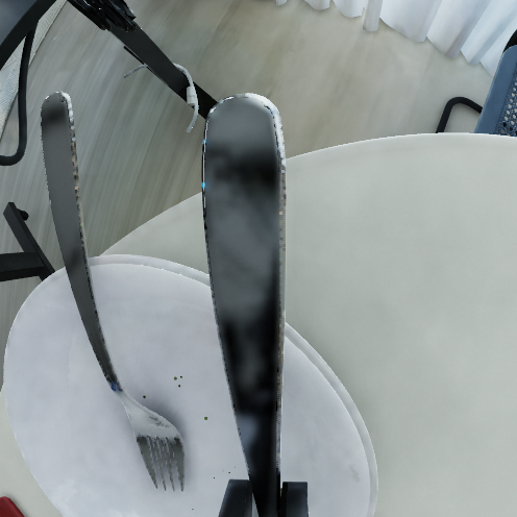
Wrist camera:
Getting the TCP in line with the spatula located at <5, 514> takes 12.7 inches left and 8.0 inches down.
The lateral and vertical move bringing the gripper in line with the silver fork located at <55, 123> is 2.6 inches left and 4.5 inches up.
Projected onto the approach axis, the distance from the fingertips to the silver fork located at <55, 123> comes to 0.5 inches.
The gripper's remaining advance to be level with the spatula located at <5, 514> is 2.9 inches.
